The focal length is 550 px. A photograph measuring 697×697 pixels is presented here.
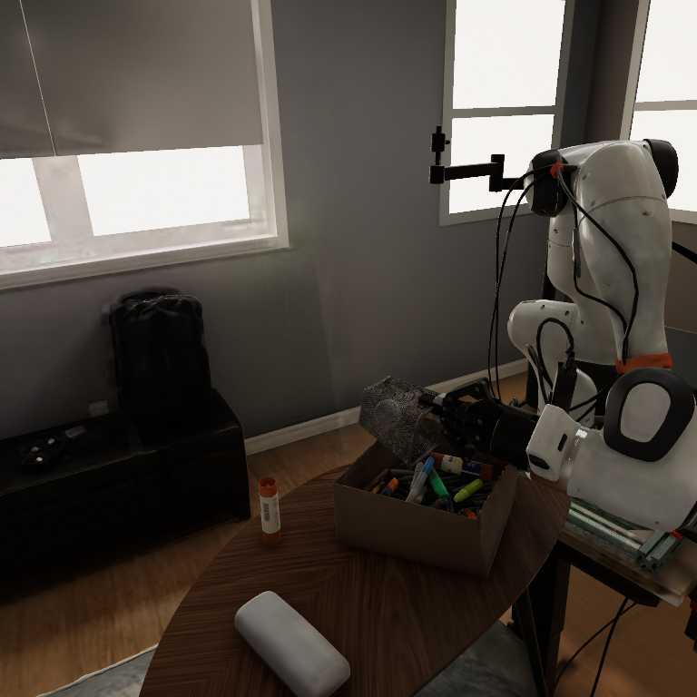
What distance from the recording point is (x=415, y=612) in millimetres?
704

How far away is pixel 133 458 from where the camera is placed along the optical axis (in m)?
1.984

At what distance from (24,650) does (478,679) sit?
148.6 cm

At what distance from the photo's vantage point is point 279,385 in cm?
273.2

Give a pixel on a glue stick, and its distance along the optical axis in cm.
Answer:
(272,523), 80.7 cm

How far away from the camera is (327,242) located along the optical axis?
2.601 metres

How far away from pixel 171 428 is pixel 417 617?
164.4 cm

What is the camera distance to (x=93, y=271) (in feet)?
7.046

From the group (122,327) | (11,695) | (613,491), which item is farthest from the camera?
(122,327)

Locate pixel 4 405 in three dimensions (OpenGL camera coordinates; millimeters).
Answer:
(-1350, -222, -2171)

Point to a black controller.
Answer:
(49,452)

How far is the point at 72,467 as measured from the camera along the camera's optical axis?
1935 mm

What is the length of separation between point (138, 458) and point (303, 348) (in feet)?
3.257

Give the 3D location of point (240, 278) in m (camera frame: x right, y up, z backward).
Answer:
(-0.481, 0.312, -2.456)

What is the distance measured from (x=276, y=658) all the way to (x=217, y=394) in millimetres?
1866

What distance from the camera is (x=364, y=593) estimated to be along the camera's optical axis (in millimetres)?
735

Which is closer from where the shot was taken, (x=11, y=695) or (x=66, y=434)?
(x=11, y=695)

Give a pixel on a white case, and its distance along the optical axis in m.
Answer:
(321, 676), 0.582 m

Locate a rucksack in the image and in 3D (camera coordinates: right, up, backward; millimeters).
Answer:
(164,330), at (-686, 66, -2069)

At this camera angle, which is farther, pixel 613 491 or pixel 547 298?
pixel 547 298

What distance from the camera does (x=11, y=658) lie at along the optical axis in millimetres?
1753

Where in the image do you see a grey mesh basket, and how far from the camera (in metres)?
(370, 400), 0.833 metres
